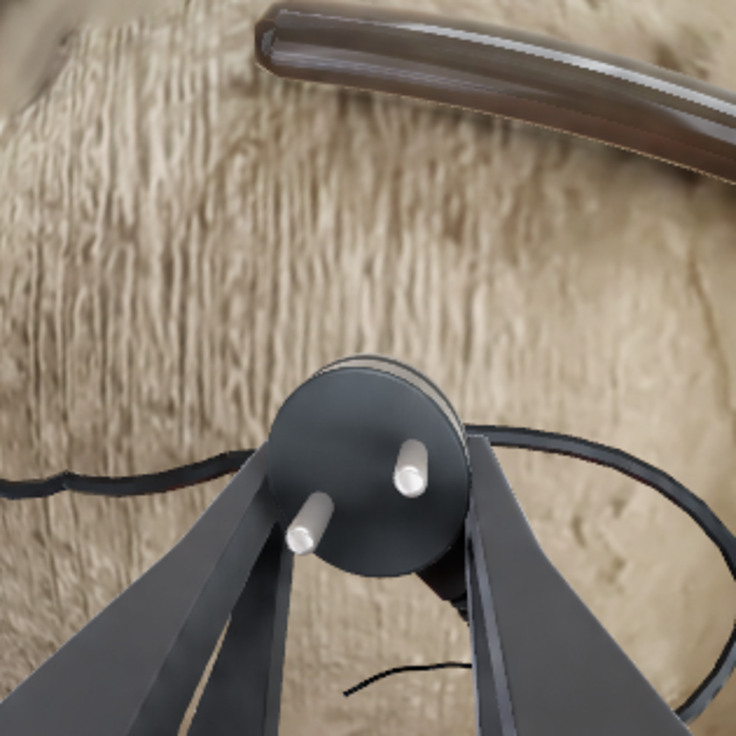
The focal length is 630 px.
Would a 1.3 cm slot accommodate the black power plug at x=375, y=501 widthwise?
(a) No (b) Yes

a

